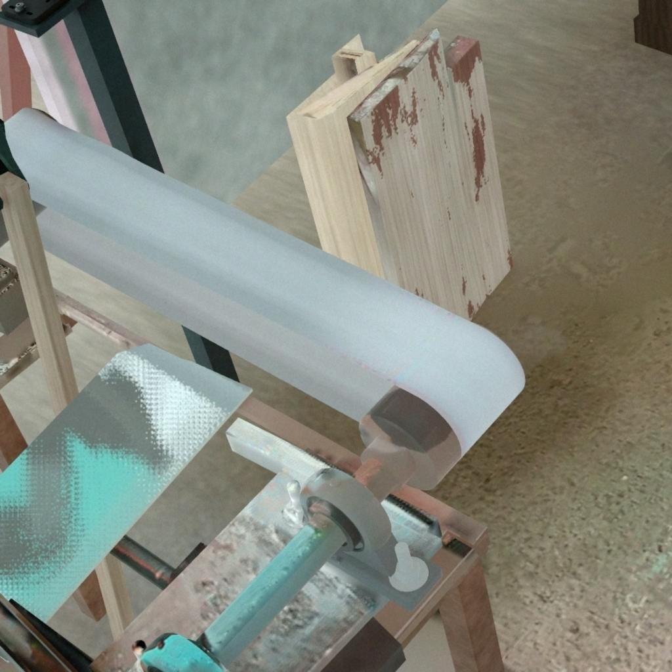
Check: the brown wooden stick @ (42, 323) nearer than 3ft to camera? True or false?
False.

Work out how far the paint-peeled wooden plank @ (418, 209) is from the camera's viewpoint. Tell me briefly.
Maybe 7.6ft.

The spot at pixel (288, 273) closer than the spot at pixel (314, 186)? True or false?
True.

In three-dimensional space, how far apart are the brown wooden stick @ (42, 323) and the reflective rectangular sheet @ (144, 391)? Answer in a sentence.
They're about 0.5ft apart.

